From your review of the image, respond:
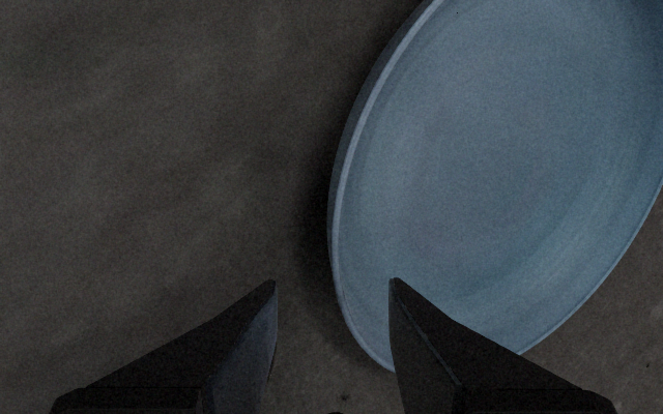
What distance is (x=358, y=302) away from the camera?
256 mm

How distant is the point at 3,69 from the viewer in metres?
0.163

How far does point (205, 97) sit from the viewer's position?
195mm

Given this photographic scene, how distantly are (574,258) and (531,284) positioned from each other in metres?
0.027

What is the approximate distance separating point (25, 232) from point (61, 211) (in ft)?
0.038

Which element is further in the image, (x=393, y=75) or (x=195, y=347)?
(x=393, y=75)

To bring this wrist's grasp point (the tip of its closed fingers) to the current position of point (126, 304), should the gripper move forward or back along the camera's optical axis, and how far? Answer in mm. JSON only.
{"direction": "forward", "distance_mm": 25}

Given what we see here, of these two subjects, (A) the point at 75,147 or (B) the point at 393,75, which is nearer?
(A) the point at 75,147

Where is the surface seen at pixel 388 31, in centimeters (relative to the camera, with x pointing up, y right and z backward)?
(6.2, 2.0, -22.1)

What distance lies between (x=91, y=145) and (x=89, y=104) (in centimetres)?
1.3

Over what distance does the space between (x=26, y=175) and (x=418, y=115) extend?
13.7cm

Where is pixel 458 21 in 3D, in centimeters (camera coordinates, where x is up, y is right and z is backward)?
(6.9, 4.7, -23.0)

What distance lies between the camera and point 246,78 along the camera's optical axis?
20.0 cm

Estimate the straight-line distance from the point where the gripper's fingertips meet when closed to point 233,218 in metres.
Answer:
0.052

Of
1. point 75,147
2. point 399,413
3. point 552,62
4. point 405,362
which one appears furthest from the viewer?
point 399,413

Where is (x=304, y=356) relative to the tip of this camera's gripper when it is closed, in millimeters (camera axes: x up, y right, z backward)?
(-41, -12, -82)

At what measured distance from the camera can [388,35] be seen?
0.729ft

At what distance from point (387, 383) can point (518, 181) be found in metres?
0.116

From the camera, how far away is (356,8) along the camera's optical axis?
21.1 centimetres

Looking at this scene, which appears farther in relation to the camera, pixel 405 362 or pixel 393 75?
pixel 393 75

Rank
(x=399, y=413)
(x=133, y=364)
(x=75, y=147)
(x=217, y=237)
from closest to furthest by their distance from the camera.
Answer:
(x=133, y=364) → (x=75, y=147) → (x=217, y=237) → (x=399, y=413)

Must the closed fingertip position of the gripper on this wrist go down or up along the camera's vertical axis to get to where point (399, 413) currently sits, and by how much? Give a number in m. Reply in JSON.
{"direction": "down", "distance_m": 0.084}

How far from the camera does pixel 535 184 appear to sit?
0.971ft

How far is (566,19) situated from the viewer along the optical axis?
0.260 m

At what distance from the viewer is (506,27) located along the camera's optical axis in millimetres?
244

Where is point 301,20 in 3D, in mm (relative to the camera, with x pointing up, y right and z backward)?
(60, -10, -202)

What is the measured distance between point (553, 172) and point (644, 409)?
0.310m
